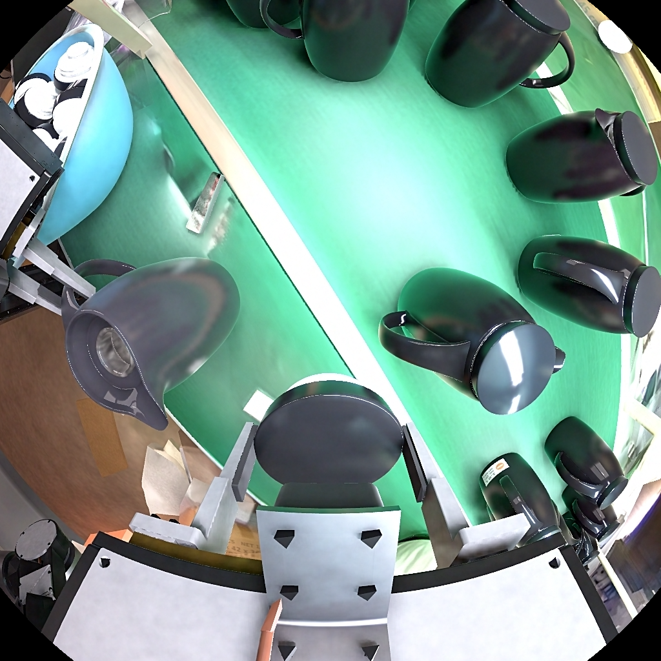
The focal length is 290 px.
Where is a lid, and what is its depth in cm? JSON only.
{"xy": [292, 443], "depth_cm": 13.0}
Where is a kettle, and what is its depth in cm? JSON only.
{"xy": [436, 303], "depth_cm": 25.8}
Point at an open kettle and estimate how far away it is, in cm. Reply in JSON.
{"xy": [119, 351], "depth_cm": 21.8}
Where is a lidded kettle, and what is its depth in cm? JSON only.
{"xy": [576, 158], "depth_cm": 18.4}
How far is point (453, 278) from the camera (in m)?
0.27
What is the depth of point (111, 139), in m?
0.23
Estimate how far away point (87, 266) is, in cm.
19.8
